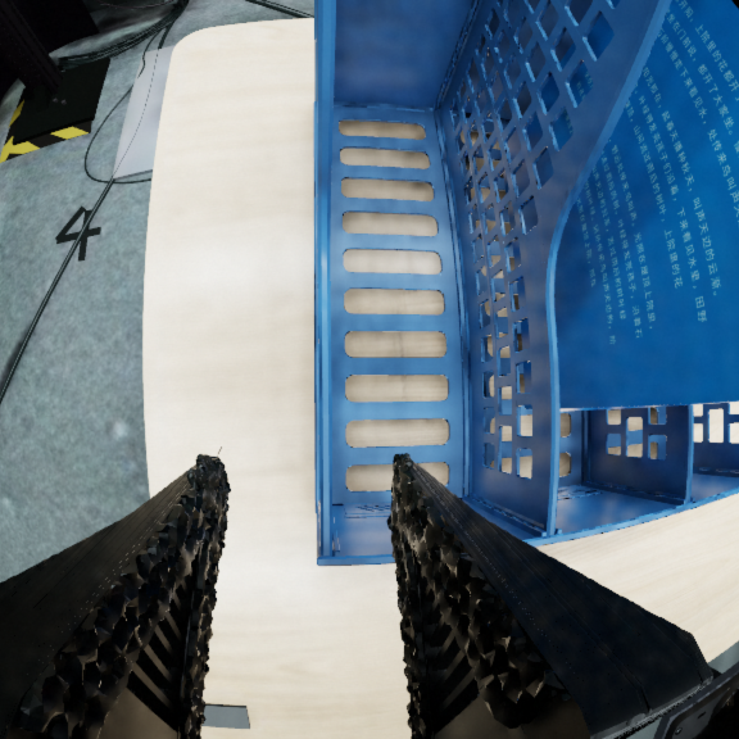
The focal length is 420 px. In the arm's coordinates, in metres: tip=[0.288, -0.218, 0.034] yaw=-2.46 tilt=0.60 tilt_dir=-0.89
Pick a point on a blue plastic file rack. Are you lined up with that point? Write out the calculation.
Blue plastic file rack: pixel (367, 64)
Going straight down, the gripper lands at: (310, 442)
Offset right in the picture ≈ 0.031 m
Offset up in the picture ≈ 0.218 m
Picture right, in the arm's axes = (cos(yaw), sin(yaw)) = (cos(-2.46), sin(-2.46)) = (-0.777, -0.630)
Picture up, in the arm's axes = (-sin(yaw), cos(yaw)) = (0.630, -0.777)
Move = offset right × picture right + offset up × picture up = 0.031 × (-0.777, -0.630) + 0.218 × (0.630, -0.777) = (0.113, -0.189) m
New position = tip + move = (0.288, -0.218) + (0.113, -0.189) = (0.401, -0.407) m
Length of the move = √(0.113² + (-0.189)²) = 0.220 m
Lined up (within 0.02 m)? 0.220 ≥ 0.02, so no
